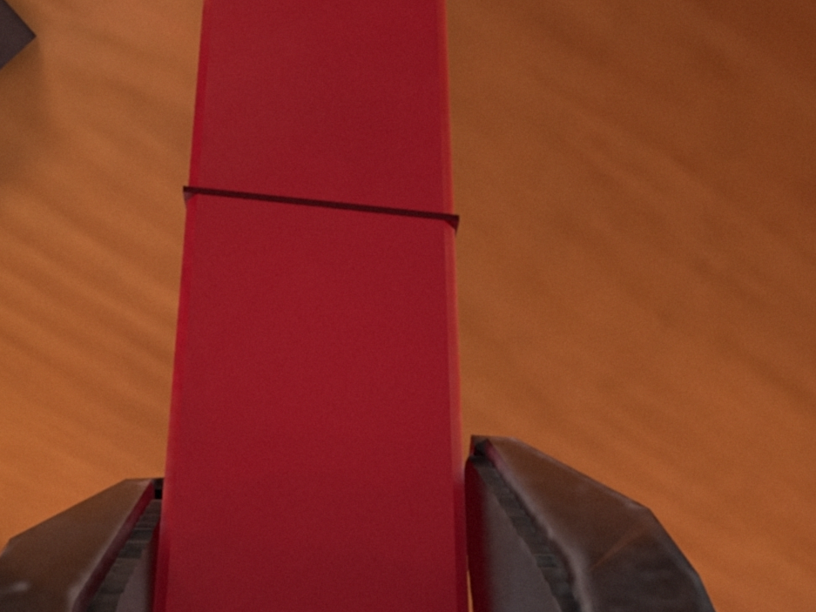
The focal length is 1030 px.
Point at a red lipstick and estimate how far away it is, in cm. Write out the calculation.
Pixel: (354, 76)
Opposite edges: (201, 22), (446, 28)
Size in the image = sqrt((446 - 201)^2 + (28 - 22)^2) = 245 px
True size ≈ 2.2 cm
Distance from the camera = focal length * true size / size in the image = 1030 * 2.2 / 245 = 9.2 cm
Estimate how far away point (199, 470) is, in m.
0.073
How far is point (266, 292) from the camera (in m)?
0.079
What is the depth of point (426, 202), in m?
0.082
